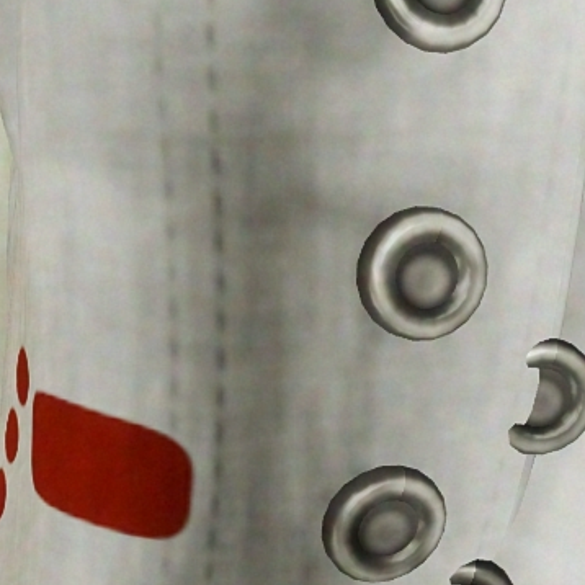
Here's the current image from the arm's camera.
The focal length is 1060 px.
I want to know how far the point at [495, 345] is from the point at [7, 412].
A) 3.8 cm B) 2.1 cm C) 6.9 cm D) 12.2 cm
A)
Depth of the point at [7, 412] from the viewer?
A) 8.3 cm B) 21.6 cm C) 13.4 cm
A)
Please tell me the depth of the point at [30, 410] as seen from the camera.
A) 4.3 cm B) 7.6 cm C) 13.5 cm
B)
